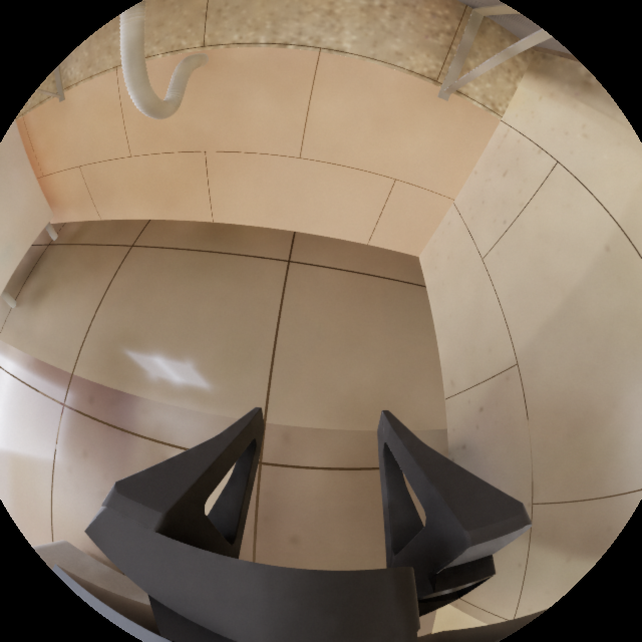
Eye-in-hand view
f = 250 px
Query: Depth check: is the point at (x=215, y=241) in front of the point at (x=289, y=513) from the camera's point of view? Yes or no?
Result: No
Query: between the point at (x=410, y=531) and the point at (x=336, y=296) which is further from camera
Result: I think the point at (x=336, y=296).
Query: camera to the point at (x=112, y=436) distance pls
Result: It's roughly 0.440 m from the lens.
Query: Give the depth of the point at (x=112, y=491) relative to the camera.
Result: About 0.035 m from the camera.
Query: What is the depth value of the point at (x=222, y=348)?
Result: Maybe 0.625 m.
